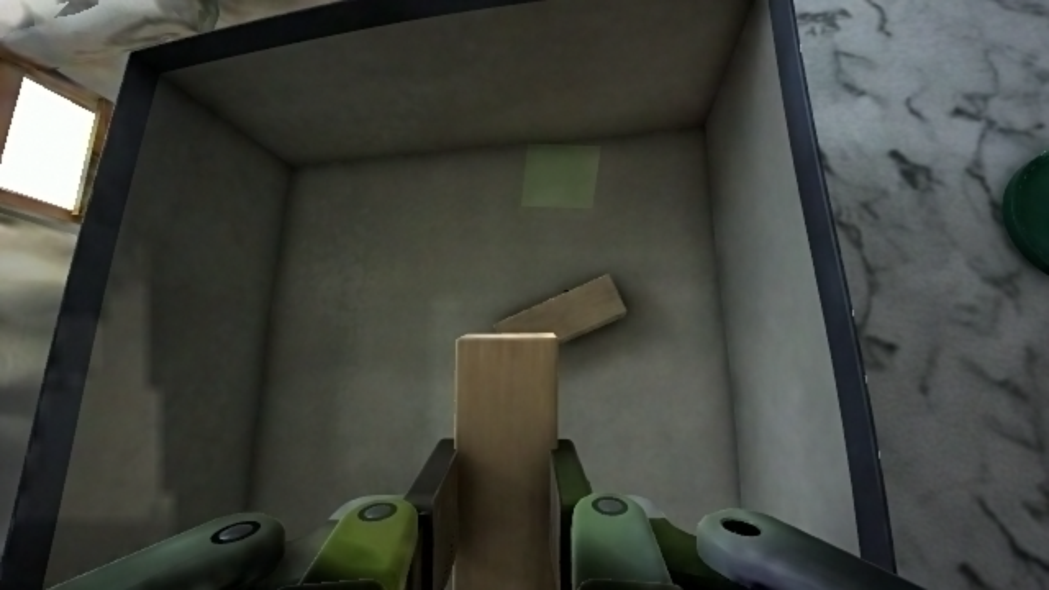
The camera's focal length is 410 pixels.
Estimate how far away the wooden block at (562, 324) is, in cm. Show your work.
Physical size ≈ 2.7 cm
Opposite edges: (551, 298), (570, 340)
Apparent size = sqrt((570 - 551)^2 + (340 - 298)^2) = 46 px
Distance from the camera = focal length * physical size / apparent size = 410 * 2.7 / 46 = 24.1 cm
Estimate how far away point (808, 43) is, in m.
0.267
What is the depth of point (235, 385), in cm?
26.0
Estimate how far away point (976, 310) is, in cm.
21.9
